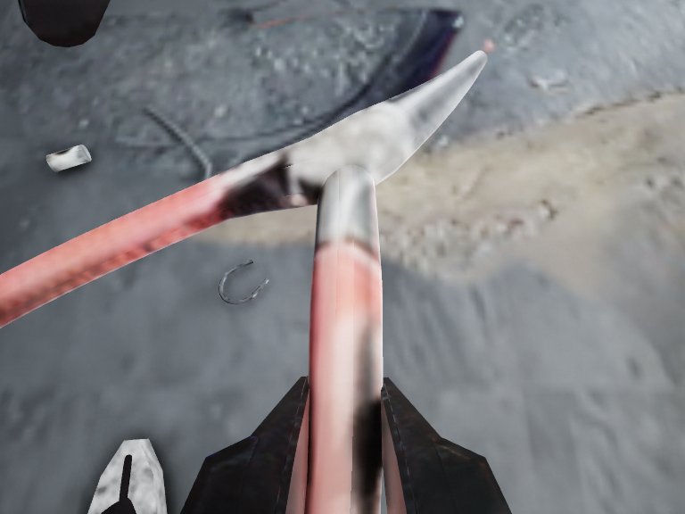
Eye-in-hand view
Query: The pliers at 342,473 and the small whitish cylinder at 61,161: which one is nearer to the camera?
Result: the pliers
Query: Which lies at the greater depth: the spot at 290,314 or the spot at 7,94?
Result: the spot at 7,94
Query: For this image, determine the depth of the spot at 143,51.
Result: 24.7 cm
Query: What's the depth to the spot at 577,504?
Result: 16.0 cm
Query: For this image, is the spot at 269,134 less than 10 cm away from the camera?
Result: nope
